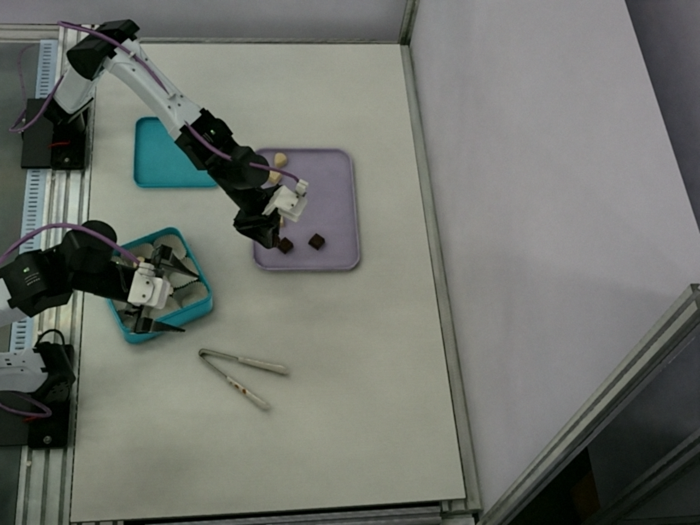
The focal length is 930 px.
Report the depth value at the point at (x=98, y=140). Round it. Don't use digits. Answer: Two hundred one centimetres
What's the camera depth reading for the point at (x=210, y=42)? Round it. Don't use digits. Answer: Two hundred twenty-one centimetres
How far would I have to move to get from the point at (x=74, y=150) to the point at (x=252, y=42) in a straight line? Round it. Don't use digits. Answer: Fifty-two centimetres
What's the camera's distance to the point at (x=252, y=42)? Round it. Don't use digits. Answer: Two hundred twenty-two centimetres
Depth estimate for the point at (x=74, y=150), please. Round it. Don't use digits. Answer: One hundred ninety-seven centimetres
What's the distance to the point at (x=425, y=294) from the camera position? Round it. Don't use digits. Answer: One hundred ninety centimetres
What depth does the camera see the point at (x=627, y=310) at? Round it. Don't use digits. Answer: One hundred eight centimetres
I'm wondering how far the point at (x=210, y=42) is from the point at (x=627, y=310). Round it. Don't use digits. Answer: One hundred forty-three centimetres
